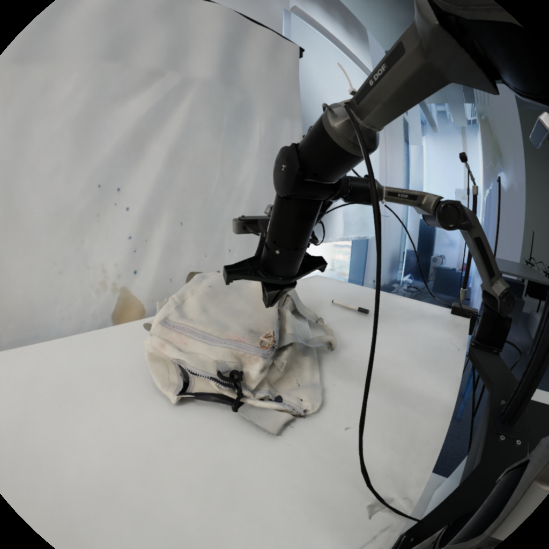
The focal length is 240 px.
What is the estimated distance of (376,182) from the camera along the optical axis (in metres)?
0.423

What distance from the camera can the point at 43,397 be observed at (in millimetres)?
258

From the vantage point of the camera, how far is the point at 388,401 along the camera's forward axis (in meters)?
0.348

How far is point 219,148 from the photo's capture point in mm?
727

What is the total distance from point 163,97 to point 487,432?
3.575ft

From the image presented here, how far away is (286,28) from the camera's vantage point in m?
1.075

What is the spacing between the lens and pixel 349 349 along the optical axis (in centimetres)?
52.7

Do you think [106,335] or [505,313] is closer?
[505,313]

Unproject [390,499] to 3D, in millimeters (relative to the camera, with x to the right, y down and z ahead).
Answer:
(136, 265, 172)

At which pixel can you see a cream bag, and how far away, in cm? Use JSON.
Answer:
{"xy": [217, 337], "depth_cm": 36.5}

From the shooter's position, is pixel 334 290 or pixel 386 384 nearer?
pixel 386 384

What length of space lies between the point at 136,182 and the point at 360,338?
2.440 feet

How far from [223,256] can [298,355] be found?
0.504 meters

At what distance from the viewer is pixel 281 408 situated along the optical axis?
32.6 cm

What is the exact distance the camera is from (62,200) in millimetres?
435

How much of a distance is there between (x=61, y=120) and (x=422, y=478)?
1012 millimetres

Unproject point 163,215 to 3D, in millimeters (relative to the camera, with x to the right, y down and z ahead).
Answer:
(-330, -175, 656)

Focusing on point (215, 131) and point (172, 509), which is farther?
point (215, 131)
